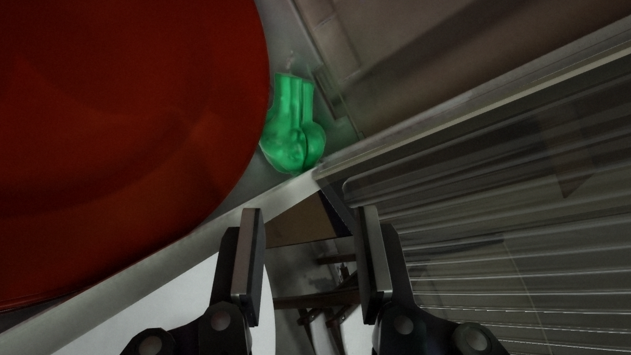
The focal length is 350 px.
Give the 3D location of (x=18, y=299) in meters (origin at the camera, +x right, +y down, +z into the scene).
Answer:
(-0.106, 0.043, 0.125)

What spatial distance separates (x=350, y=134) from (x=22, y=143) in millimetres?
170

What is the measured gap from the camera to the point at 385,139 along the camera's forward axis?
0.183 metres

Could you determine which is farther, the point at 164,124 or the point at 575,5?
the point at 164,124

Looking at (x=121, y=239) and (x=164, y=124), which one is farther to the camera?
(x=164, y=124)

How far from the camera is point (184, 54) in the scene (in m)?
0.213

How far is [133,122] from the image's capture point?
187 millimetres

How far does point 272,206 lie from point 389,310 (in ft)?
0.333

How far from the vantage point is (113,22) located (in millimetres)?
193

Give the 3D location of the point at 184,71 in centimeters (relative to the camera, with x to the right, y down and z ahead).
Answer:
(-7.8, -6.3, 21.0)

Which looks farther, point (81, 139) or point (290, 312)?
point (290, 312)

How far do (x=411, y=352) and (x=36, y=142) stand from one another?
0.176m

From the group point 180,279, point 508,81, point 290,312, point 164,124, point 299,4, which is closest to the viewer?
point 508,81

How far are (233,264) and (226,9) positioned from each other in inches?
6.78

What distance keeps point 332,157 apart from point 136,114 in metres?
0.111

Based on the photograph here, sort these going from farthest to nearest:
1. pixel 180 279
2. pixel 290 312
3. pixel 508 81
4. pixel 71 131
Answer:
pixel 290 312, pixel 180 279, pixel 71 131, pixel 508 81

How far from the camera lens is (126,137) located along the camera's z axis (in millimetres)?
183

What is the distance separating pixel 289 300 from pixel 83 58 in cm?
124.1

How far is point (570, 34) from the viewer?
0.467ft

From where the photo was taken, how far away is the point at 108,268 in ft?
0.476

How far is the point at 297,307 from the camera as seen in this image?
1288 millimetres

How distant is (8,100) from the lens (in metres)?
0.156

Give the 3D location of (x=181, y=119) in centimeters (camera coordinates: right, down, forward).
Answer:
(-7.5, -3.3, 19.7)
